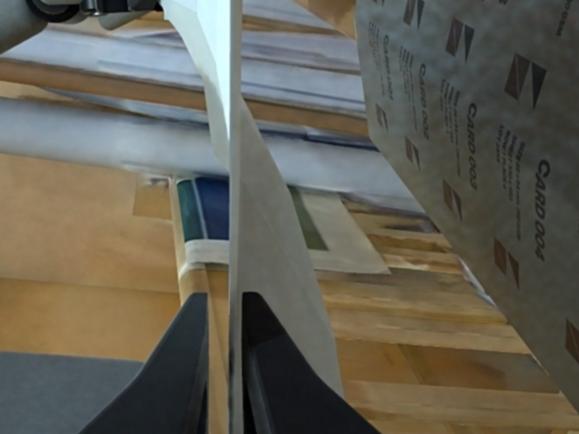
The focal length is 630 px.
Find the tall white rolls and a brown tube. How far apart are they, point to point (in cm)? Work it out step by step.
Tall white rolls: at (109, 138), depth: about 166.8 cm
Brown tube: at (114, 88), depth: about 156.3 cm
Gap in the image plane: about 12.5 cm
Depth gap = 166.8 - 156.3 = 10.5 cm
Distance = sqrt(gap in the image plane^2 + depth gap^2) = sqrt(12.5^2 + 10.5^2) = 16.3 cm
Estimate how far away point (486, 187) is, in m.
0.283
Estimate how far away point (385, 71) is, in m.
0.395
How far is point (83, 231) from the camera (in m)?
1.973
